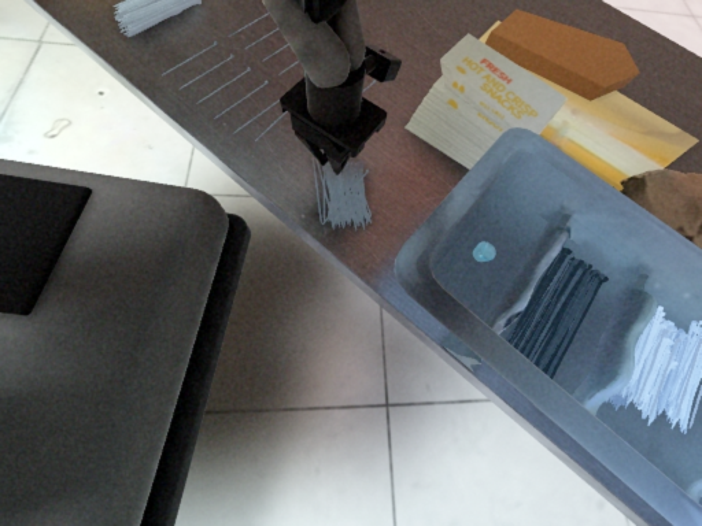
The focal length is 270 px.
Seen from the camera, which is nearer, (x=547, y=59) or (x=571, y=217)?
(x=571, y=217)

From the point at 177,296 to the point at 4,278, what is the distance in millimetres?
160

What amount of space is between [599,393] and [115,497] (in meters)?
0.490

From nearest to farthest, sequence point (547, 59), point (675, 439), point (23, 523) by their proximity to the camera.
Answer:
1. point (23, 523)
2. point (675, 439)
3. point (547, 59)

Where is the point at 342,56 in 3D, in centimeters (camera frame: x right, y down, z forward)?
(-0.7, -17.1, 22.0)

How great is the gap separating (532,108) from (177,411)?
0.624 m

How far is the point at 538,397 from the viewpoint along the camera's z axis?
240mm

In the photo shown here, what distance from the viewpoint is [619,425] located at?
1.076ft

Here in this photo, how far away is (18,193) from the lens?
0.976ft

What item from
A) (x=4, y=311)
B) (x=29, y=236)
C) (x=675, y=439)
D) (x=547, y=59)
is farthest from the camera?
(x=547, y=59)

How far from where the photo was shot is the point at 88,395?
25.1cm

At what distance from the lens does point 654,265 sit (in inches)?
13.20

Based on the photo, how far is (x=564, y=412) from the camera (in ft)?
0.781

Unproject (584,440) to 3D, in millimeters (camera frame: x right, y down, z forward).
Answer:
(205, 156, 233)

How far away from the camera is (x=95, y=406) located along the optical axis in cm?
24.9

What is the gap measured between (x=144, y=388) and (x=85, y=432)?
5.1cm

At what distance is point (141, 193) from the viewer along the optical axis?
0.320m

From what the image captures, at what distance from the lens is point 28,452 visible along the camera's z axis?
0.234 m

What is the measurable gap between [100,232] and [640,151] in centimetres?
83.3

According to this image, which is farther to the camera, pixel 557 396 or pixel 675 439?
pixel 675 439

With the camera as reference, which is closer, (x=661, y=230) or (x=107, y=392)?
(x=107, y=392)

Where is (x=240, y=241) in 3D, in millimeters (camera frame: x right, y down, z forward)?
(-173, -33, 416)

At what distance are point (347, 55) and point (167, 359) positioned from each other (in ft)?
1.130
